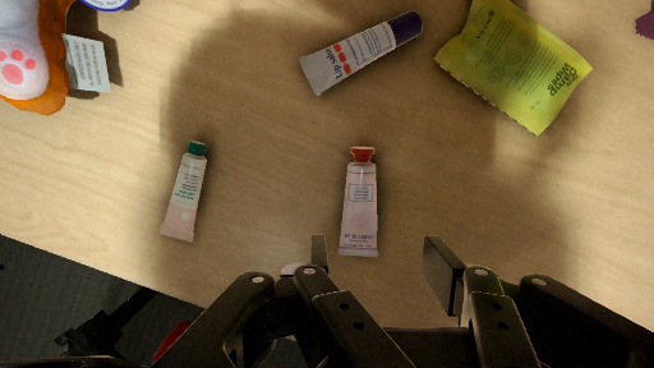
If I'm looking through this camera, how far away is the green capped tube at pixel x=171, y=225, in meters?
0.233
How much is the distance from the yellow green packet at pixel x=519, y=79 to the pink tube at pixel x=358, y=187, in meters?
0.129
Tell me how far into the scene the pink tube at pixel x=358, y=187 sits, measured from the camera. (Unit: meters)
0.223
More than 0.09 m between the camera and the yellow green packet at pixel x=519, y=79?
yes
